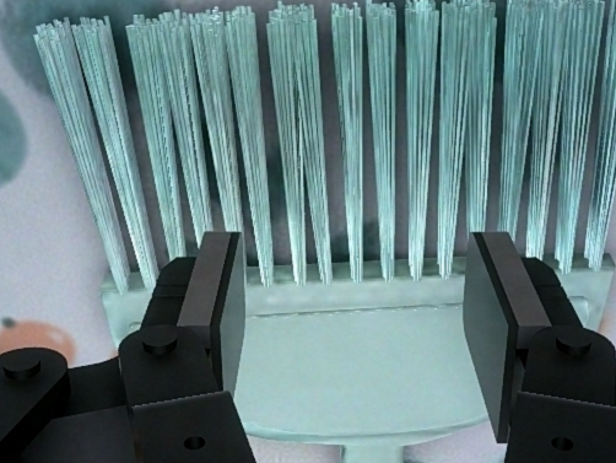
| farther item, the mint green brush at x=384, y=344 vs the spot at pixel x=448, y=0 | mint green brush at x=384, y=344 |
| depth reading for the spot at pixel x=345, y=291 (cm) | 21.6 |
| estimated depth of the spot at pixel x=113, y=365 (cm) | 14.1 |
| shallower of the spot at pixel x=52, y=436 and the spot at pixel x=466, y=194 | spot at pixel x=52, y=436 |
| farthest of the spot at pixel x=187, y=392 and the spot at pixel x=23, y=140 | spot at pixel x=23, y=140 |
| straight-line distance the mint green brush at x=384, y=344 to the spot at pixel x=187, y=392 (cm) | 10.3 |
